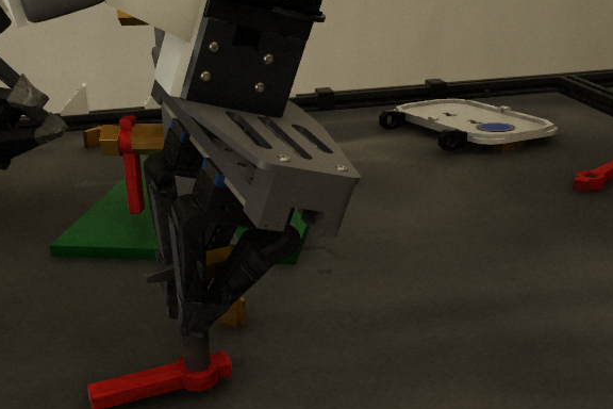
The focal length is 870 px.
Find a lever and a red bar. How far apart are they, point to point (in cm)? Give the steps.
Lever: pixel (135, 164), depth: about 60.1 cm
Red bar: pixel (193, 371), depth: about 41.5 cm
Gap in the image plane: about 11.7 cm
Depth gap = 60.1 - 41.5 = 18.6 cm
Straight-line distance = sqrt(gap in the image plane^2 + depth gap^2) = sqrt(11.7^2 + 18.6^2) = 22.0 cm
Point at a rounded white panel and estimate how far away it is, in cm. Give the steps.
Position in the image: (468, 121)
Edges: (378, 123), (557, 127)
Apparent span = sqrt((557 - 378)^2 + (127 - 123)^2) = 179 px
Real span: about 16.6 cm
Distance from the camera = focal length * real span / apparent span = 870 * 16.6 / 179 = 80.7 cm
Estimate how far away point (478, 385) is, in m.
0.413
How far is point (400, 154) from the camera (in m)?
0.777
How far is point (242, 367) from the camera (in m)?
0.441
